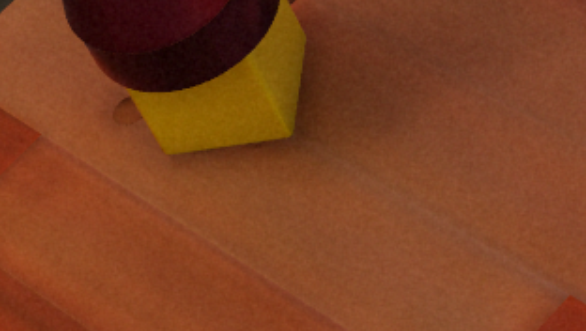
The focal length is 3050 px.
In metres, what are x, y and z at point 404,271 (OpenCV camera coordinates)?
(0.022, 0.021, 0.609)

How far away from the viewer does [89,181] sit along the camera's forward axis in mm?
655

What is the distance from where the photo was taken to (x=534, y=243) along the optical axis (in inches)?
23.70

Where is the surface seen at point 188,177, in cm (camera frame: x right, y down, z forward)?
(-2.2, 0.3, 64.6)

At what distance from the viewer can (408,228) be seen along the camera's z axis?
2.020ft

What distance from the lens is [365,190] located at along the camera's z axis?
62.6 centimetres

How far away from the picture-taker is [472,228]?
0.610 meters

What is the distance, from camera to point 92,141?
0.662 meters

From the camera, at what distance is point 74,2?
23.83 inches

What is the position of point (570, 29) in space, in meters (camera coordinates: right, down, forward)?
(0.058, -0.028, 0.635)

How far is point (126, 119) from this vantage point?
2.175ft

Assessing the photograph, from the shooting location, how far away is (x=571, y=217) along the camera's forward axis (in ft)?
1.978
